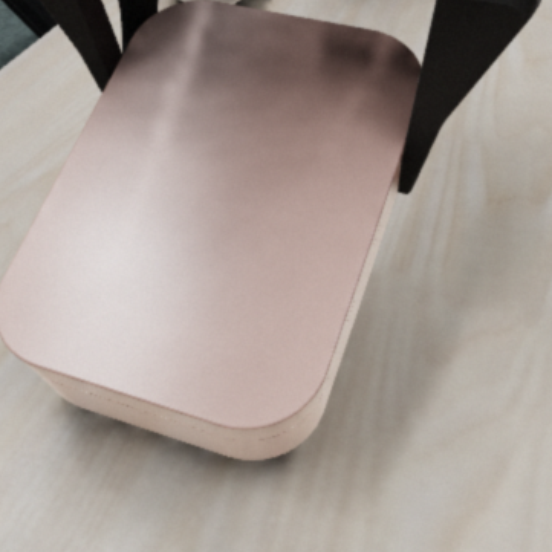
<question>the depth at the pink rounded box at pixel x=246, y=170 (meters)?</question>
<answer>0.217 metres</answer>
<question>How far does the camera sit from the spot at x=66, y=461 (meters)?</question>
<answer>0.220 metres</answer>
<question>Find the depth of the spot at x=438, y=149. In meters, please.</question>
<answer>0.353 metres</answer>
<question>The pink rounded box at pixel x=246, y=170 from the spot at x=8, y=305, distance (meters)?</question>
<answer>0.071 metres</answer>
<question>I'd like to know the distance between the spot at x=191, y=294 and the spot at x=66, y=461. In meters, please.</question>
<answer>0.062 metres</answer>
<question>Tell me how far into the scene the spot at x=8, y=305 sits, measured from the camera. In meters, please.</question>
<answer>0.202 metres</answer>
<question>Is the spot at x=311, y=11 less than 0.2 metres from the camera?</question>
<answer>No</answer>
